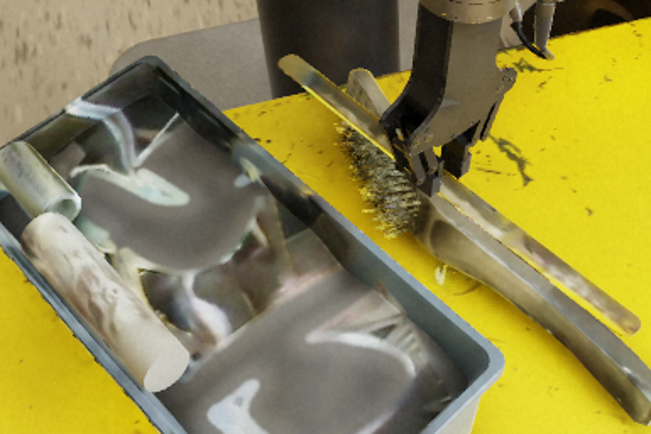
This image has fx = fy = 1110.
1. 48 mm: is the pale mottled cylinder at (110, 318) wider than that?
no
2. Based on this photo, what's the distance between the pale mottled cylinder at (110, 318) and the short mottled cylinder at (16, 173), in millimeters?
133 mm
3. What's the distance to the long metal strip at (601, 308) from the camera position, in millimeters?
621 mm
